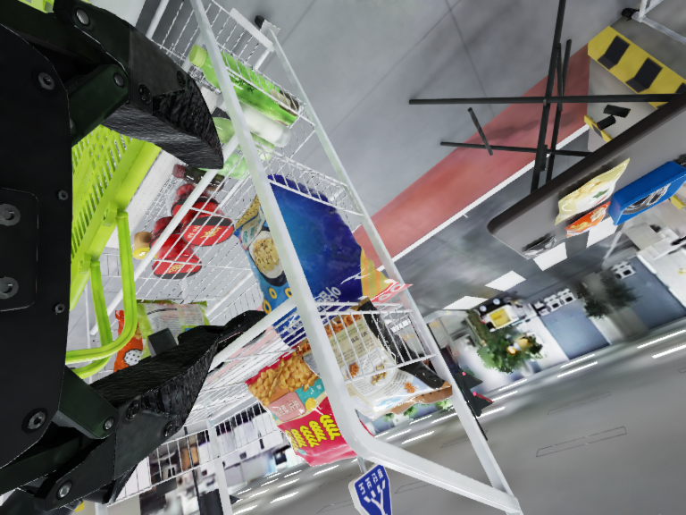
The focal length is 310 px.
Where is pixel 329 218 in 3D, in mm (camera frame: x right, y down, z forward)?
(-23, -64, 513)

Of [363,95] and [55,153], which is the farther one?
[363,95]

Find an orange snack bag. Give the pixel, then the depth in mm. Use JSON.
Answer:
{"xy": [578, 224], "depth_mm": 1225}

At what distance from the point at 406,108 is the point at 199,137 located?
143.5 centimetres

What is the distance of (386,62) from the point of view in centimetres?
115.5

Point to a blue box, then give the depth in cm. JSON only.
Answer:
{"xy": [650, 186], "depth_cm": 108.6}

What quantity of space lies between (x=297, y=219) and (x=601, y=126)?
1.03 metres

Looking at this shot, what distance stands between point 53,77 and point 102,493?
553 millimetres

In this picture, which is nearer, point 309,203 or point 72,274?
point 72,274

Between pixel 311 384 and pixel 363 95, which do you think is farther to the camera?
pixel 363 95

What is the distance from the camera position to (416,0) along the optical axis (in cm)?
100.9

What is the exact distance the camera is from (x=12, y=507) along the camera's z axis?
0.36 metres

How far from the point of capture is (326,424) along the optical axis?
519 millimetres

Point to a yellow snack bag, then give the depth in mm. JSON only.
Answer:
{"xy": [577, 196], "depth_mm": 922}

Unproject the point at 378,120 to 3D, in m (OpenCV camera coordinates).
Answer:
(0.158, -0.613, 1.382)

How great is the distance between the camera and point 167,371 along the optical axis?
5.17 inches

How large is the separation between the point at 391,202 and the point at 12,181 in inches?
79.96

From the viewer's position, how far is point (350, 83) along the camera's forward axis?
3.854 ft

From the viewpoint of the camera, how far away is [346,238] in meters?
0.49

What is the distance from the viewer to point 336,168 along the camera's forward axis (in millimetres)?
652

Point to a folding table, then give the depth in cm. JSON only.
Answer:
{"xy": [534, 221], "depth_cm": 107.8}

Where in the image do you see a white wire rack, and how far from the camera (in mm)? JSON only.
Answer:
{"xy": [297, 277], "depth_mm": 333}
